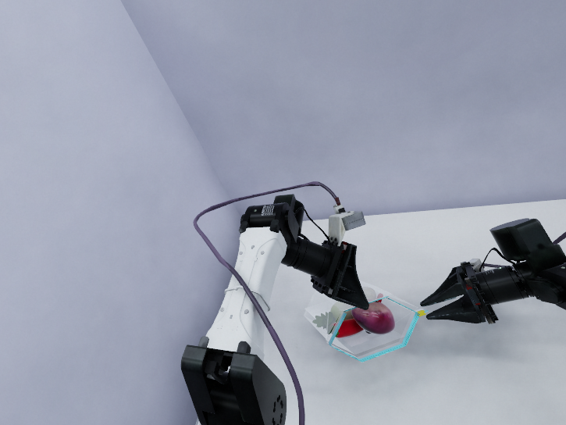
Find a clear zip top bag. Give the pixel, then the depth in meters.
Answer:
[319, 311], 0.656 meters

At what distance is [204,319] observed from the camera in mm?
816

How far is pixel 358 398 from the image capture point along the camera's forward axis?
645 millimetres

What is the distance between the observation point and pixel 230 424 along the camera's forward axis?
1.121ft

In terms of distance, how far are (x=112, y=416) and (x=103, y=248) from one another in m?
0.30

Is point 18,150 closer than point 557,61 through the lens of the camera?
Yes

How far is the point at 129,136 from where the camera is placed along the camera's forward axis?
60.4 cm

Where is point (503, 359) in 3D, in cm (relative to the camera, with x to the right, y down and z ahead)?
(41.5, 27.9, 63.2)

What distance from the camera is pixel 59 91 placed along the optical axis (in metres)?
0.46

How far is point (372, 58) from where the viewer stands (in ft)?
2.12

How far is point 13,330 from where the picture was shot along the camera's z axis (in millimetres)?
379

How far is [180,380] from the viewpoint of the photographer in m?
0.70

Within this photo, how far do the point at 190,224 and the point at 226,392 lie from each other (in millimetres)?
508

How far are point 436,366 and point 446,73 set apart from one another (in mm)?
609

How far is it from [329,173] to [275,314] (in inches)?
16.91

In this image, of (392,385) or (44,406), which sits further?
(392,385)

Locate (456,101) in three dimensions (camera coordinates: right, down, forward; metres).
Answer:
(0.382, -0.254, 0.697)

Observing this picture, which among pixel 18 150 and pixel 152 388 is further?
pixel 152 388
